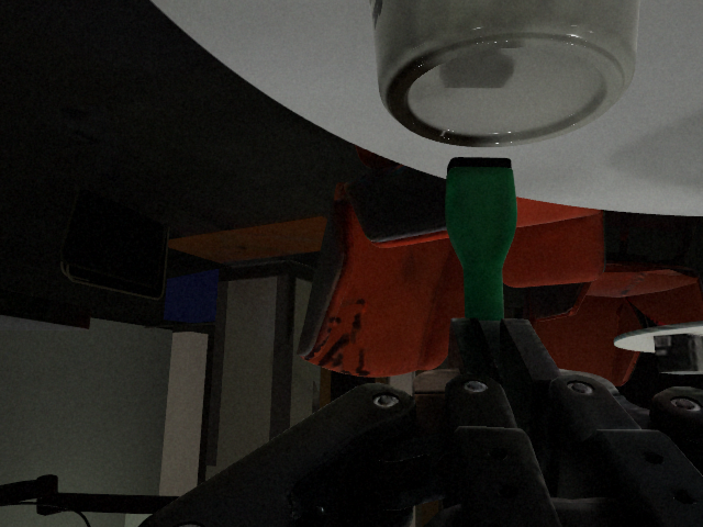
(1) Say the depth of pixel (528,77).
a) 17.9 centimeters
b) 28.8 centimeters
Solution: a) 17.9 centimeters
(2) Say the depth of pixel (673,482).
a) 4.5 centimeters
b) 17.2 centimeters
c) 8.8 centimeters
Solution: c) 8.8 centimeters
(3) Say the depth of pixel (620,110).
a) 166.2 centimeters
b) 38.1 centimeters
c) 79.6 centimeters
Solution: b) 38.1 centimeters
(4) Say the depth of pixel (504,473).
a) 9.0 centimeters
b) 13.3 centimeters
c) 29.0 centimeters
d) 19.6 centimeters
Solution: a) 9.0 centimeters
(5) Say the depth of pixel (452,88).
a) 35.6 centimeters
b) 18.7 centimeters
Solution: b) 18.7 centimeters
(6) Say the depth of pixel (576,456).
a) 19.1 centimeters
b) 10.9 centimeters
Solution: b) 10.9 centimeters
